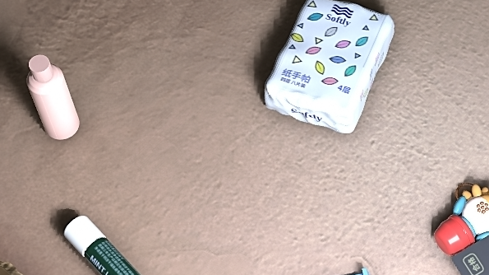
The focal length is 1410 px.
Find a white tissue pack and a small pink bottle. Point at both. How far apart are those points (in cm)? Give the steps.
White tissue pack: at (320, 65), depth ≈ 84.9 cm
Small pink bottle: at (63, 115), depth ≈ 82.5 cm
Difference across the image ≈ 15.1 cm
Depth difference = 84.9 − 82.5 = 2.4 cm
Straight-line distance = √(difference across the image² + depth difference²) = √(15.1² + 2.4²) = 15.3 cm
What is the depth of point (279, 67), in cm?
84.7
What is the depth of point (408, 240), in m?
0.82
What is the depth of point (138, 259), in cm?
80.9
